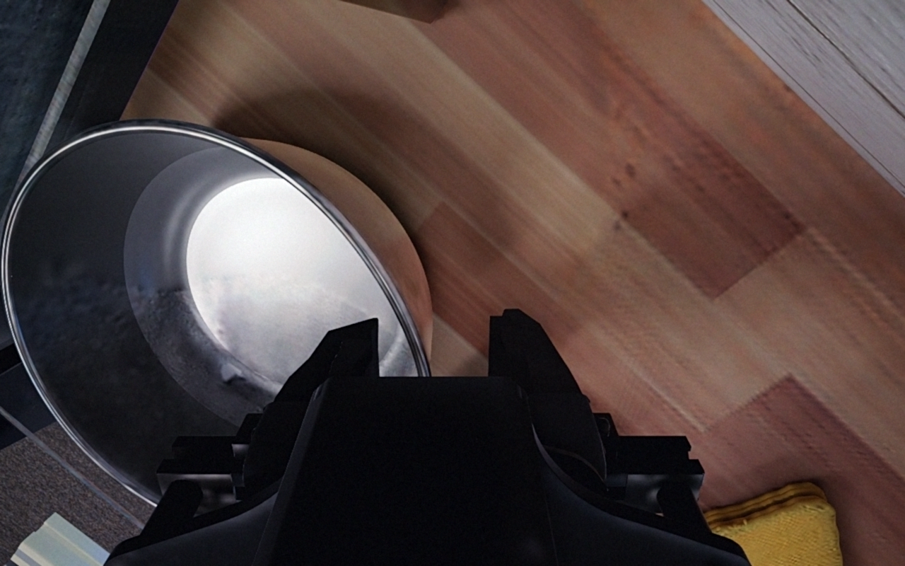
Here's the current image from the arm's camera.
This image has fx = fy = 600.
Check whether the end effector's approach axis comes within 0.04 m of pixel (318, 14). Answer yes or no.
no

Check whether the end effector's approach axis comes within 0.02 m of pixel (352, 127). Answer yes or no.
no

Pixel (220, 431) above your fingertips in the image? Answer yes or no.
no

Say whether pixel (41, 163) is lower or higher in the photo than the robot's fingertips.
higher

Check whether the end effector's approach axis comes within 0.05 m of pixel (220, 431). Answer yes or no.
no

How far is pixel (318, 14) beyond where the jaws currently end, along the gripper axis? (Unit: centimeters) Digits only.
4.2

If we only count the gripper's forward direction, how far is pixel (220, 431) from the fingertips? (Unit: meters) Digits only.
0.029

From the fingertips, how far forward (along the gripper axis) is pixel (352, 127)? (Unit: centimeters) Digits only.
3.9

